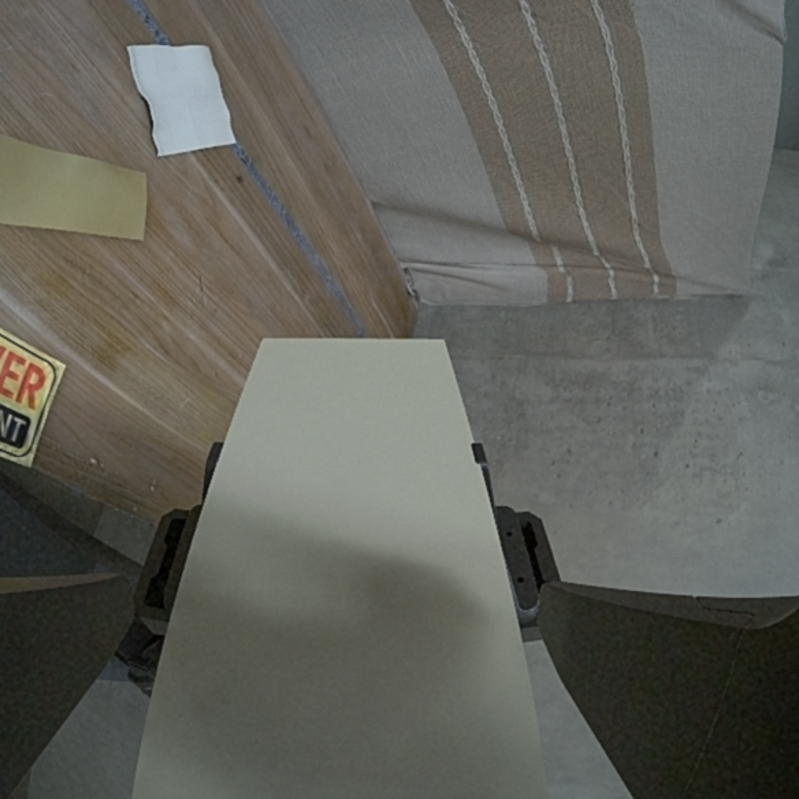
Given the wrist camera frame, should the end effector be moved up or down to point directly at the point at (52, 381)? Up.
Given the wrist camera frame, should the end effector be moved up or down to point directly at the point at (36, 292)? Up.
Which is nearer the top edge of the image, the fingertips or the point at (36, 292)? The point at (36, 292).
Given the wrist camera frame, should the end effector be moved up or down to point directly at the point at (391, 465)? Up.
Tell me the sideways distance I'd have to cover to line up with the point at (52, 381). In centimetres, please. 27.7 cm to the left.
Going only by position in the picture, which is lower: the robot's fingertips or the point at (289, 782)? The point at (289, 782).
